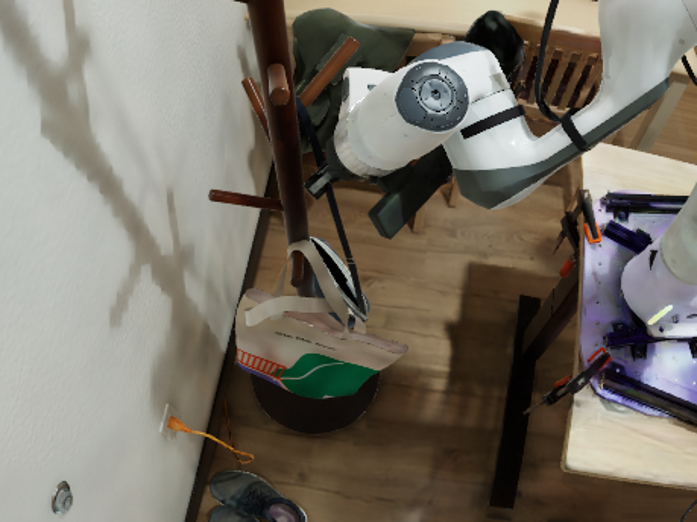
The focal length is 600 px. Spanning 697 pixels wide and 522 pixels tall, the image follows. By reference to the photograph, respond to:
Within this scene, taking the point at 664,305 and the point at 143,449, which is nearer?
the point at 664,305

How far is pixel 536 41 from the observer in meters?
1.37

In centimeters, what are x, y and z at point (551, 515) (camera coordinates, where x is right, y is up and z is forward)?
(62.8, -74.9, 162.2)

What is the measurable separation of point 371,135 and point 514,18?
3.128 feet

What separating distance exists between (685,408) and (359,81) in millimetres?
785

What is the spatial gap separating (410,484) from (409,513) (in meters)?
0.09

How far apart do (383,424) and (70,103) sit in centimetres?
133.9

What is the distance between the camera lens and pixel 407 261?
201.7cm

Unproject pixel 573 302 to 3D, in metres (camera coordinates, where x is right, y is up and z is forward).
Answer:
(0.538, -0.099, 1.364)

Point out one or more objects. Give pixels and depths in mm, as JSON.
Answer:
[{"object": "tote bag", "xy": [316, 345], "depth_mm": 1326}]

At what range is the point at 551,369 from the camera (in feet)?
6.02

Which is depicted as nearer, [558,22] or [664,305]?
[664,305]

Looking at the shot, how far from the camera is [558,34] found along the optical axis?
4.342 ft

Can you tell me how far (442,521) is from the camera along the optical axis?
5.322 feet

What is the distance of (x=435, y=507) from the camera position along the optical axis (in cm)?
164.2

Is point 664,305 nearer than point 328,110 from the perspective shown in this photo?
Yes

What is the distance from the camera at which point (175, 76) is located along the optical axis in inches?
43.11

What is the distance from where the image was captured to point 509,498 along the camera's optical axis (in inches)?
61.28
